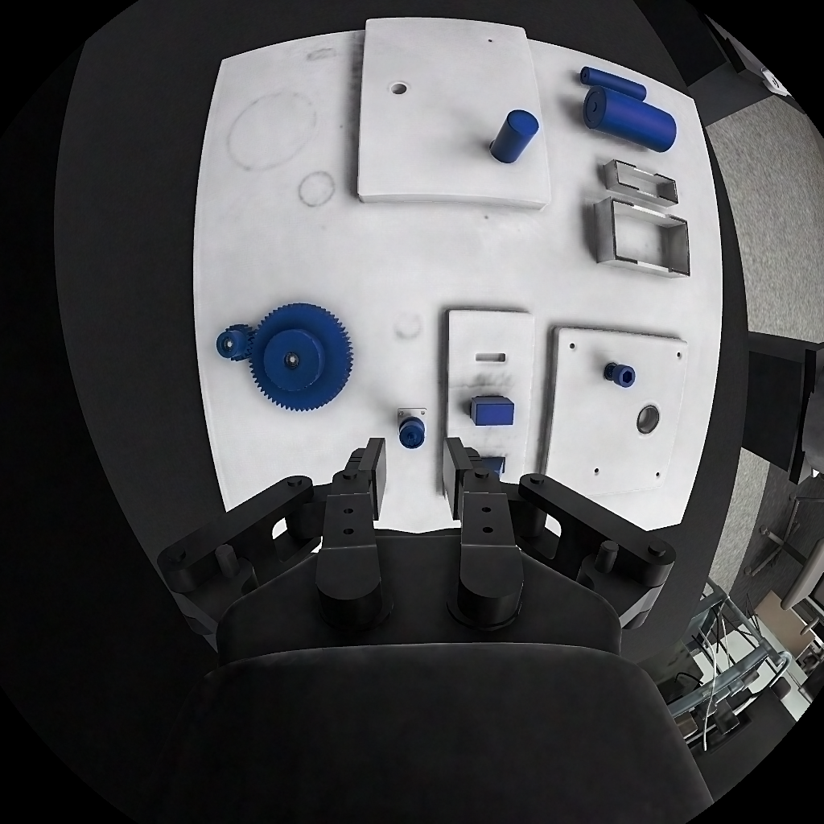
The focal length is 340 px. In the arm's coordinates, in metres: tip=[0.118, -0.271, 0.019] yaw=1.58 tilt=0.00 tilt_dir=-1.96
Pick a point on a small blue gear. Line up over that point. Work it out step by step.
Small blue gear: pixel (238, 336)
Where the gripper would land: (414, 440)
Gap right in the image ~ -0.097 m
Gap up in the image ~ 0.059 m
Image right, in the arm's axes = (cos(yaw), sin(yaw)) = (cos(1.58), sin(1.58)) = (-0.009, 1.000)
Image up, in the arm's axes = (-sin(yaw), cos(yaw)) = (-1.000, -0.009)
Move = gap right * image right + gap up * image up = -0.097 * (-0.009, 1.000) + 0.059 * (-1.000, -0.009) = (-0.058, -0.098) m
Goal = tip + move = (0.118, -0.271) + (-0.058, -0.098) = (0.060, -0.369) m
Distance to move = sqrt((-0.058)**2 + (-0.098)**2) = 0.114 m
Lined up before moving (within 0.02 m)? 0.114 >= 0.02, so no
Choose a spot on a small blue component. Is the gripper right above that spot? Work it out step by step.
Small blue component: pixel (411, 426)
Where the gripper would land: (414, 440)
Gap right in the image ~ -0.001 m
Gap up in the image ~ 0.009 m
Image right, in the arm's axes = (cos(yaw), sin(yaw)) = (cos(1.58), sin(1.58)) = (-0.009, 1.000)
Image up, in the arm's axes = (-sin(yaw), cos(yaw)) = (-1.000, -0.009)
Move = gap right * image right + gap up * image up = -0.001 * (-0.009, 1.000) + 0.009 * (-1.000, -0.009) = (-0.009, -0.001) m
Goal = tip + move = (0.118, -0.271) + (-0.009, -0.001) = (0.109, -0.272) m
Distance to move = sqrt((-0.009)**2 + (-0.001)**2) = 0.009 m
Lined up (within 0.02 m)? 0.009 < 0.02, so yes
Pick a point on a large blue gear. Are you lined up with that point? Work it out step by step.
Large blue gear: pixel (323, 362)
Where the gripper would land: (414, 440)
Gap right in the image ~ -0.049 m
Gap up in the image ~ 0.040 m
Image right, in the arm's axes = (cos(yaw), sin(yaw)) = (cos(1.58), sin(1.58)) = (-0.009, 1.000)
Image up, in the arm's axes = (-sin(yaw), cos(yaw)) = (-1.000, -0.009)
Move = gap right * image right + gap up * image up = -0.049 * (-0.009, 1.000) + 0.040 * (-1.000, -0.009) = (-0.040, -0.049) m
Goal = tip + move = (0.118, -0.271) + (-0.040, -0.049) = (0.078, -0.320) m
Distance to move = sqrt((-0.040)**2 + (-0.049)**2) = 0.063 m
Lined up (within 0.02 m)? 0.063 >= 0.02, so no
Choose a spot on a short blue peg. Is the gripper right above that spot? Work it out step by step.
Short blue peg: pixel (513, 145)
Where the gripper would land: (414, 440)
Gap right in the image ~ 0.050 m
Gap up in the image ~ 0.156 m
Image right, in the arm's axes = (cos(yaw), sin(yaw)) = (cos(1.58), sin(1.58)) = (-0.009, 1.000)
Image up, in the arm's axes = (-sin(yaw), cos(yaw)) = (-1.000, -0.009)
Move = gap right * image right + gap up * image up = 0.050 * (-0.009, 1.000) + 0.156 * (-1.000, -0.009) = (-0.156, 0.049) m
Goal = tip + move = (0.118, -0.271) + (-0.156, 0.049) = (-0.038, -0.222) m
Distance to move = sqrt((-0.156)**2 + 0.049**2) = 0.164 m
Lined up (within 0.02 m)? 0.164 >= 0.02, so no
